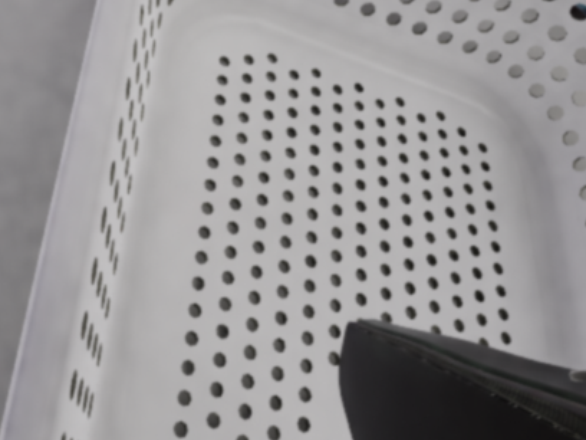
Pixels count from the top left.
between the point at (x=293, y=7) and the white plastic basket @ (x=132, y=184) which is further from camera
The point at (x=293, y=7).
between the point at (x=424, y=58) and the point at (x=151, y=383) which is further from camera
The point at (x=424, y=58).
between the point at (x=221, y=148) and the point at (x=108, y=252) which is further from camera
The point at (x=221, y=148).
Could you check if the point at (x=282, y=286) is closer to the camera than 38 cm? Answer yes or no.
yes
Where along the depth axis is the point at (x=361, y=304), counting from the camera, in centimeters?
It's roughly 30.2 cm from the lens.
